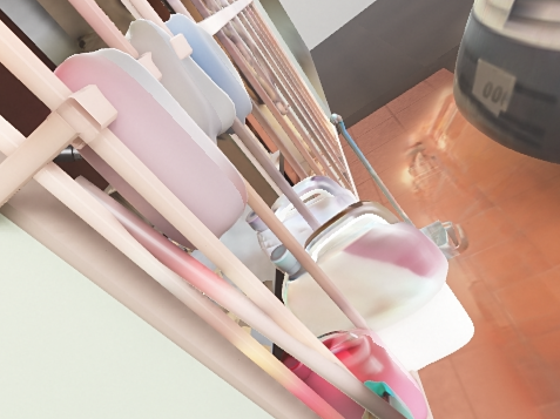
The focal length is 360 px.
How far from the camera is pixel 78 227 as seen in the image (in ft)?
0.94

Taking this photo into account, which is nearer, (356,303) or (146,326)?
(146,326)

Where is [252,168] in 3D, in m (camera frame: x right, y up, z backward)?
(-0.062, 0.092, -0.829)

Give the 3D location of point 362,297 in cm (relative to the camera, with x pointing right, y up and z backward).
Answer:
(10.6, -11.5, -46.0)

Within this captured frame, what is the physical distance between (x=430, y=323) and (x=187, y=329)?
0.33 m

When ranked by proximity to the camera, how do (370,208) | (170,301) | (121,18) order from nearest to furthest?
(170,301) < (370,208) < (121,18)

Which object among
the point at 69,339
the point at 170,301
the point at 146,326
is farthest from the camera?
the point at 170,301

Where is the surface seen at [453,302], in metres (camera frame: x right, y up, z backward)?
(0.238, -0.128, -0.491)

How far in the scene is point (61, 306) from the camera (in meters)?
0.25

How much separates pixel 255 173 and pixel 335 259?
1.423 feet

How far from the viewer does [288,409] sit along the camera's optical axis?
15.90 inches

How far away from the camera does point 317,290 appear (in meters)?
0.47

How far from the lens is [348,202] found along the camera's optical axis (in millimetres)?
535

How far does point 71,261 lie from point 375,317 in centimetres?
35.3

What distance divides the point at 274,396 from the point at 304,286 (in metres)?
0.14

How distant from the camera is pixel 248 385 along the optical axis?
0.36 meters

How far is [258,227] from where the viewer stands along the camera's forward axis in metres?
0.57

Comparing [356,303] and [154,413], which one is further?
[356,303]

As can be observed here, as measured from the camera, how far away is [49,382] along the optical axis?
0.22m

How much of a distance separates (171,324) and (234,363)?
0.09m

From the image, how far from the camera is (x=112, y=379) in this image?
0.26m

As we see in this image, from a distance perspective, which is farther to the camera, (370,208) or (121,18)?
(121,18)

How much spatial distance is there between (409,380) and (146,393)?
0.35 meters
